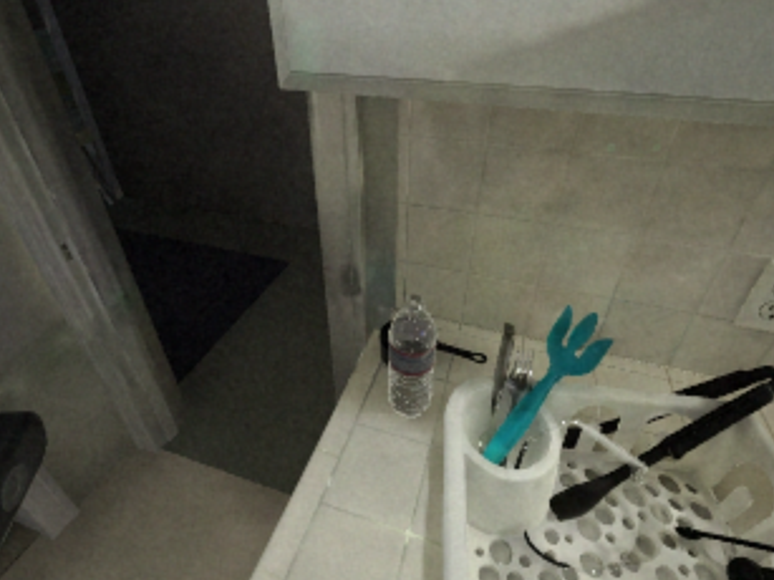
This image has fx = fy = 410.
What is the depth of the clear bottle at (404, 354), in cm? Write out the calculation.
True span ≈ 6.0 cm
Endpoints: (388, 354), (436, 354)
Span in the image = 436 − 388 = 48 px
Distance = focal length × true span ÷ span in the image = 410 × 6.0 ÷ 48 = 51.2 cm
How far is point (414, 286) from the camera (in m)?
0.738
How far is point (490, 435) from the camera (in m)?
0.489
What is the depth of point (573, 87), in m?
0.235
